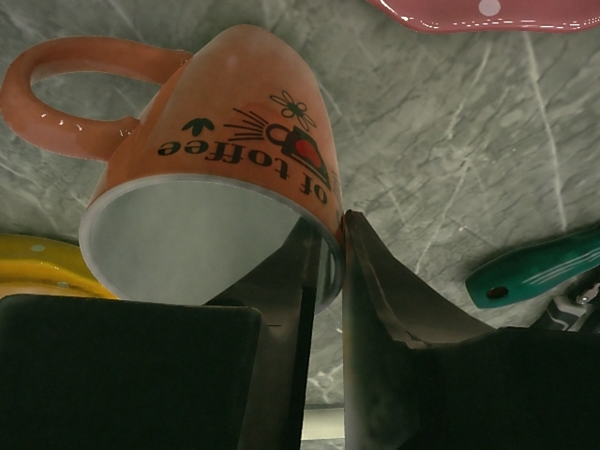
1. Give me the range from the camera to the green screwdriver seen at (561, 262). Tell me briefly.
I'd say 263 mm.
2. Work out how far the green screwdriver seen at (561, 262) is from the orange-brown mug seen at (218, 197). Tell me briefly.
~186 mm
3. Camera-to-orange-brown mug seen at (218, 197) range? Tell me briefly.
Maybe 186 mm.
4. Tell me the distance from the viewpoint to point (585, 314). Tell me briefly.
340 mm, roughly.
